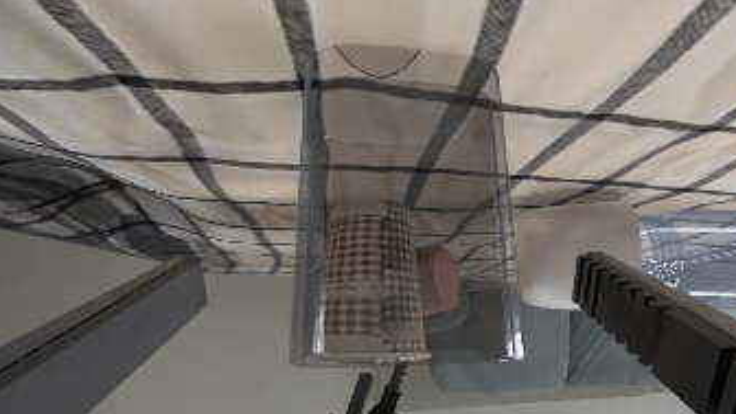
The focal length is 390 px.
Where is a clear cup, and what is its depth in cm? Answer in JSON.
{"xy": [395, 231], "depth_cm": 9.4}
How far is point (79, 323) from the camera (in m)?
0.060
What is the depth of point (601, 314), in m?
0.085
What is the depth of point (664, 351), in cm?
6.5
